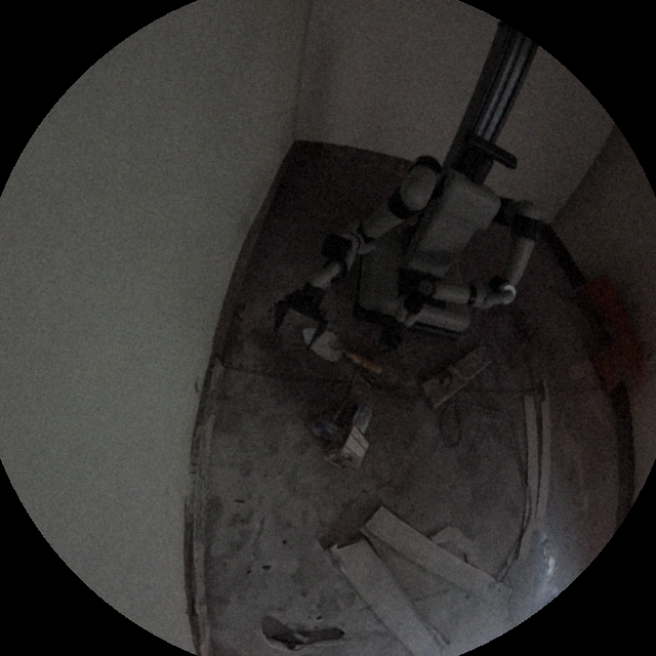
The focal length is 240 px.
**Depth estimate for the point at 308,126, please.
a) 49.1 cm
b) 254.4 cm
c) 147.0 cm
d) 85.0 cm**
c) 147.0 cm

**Depth estimate for the point at 578,369, please.
a) 106.9 cm
b) 49.9 cm**
a) 106.9 cm

**Depth estimate for the point at 541,447, please.
a) 78.4 cm
b) 37.1 cm**
a) 78.4 cm

**Depth estimate for the point at 310,147, please.
a) 90.2 cm
b) 541.6 cm
c) 163.9 cm
d) 297.9 cm**
c) 163.9 cm

**Depth estimate for the trowel at pixel 330,351, please.
a) 185.1 cm
b) 91.1 cm
c) 376.1 cm**
b) 91.1 cm

**Depth estimate for the long pale strip at pixel 427,551, please.
a) 191.5 cm
b) 54.8 cm
c) 102.5 cm
d) 29.3 cm**
b) 54.8 cm

